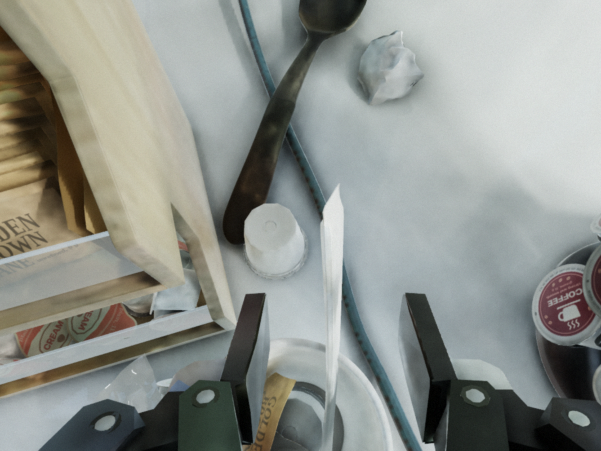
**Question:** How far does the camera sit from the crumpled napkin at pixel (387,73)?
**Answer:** Around 0.361 meters.

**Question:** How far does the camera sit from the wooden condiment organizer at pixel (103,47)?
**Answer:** Around 0.171 meters.

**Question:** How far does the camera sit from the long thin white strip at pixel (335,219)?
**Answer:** Around 0.132 meters.

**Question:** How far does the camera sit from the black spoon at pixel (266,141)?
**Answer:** Around 0.338 meters.

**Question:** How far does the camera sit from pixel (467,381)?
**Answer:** Around 0.093 meters.

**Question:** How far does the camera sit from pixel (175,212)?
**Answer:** Around 0.221 meters.

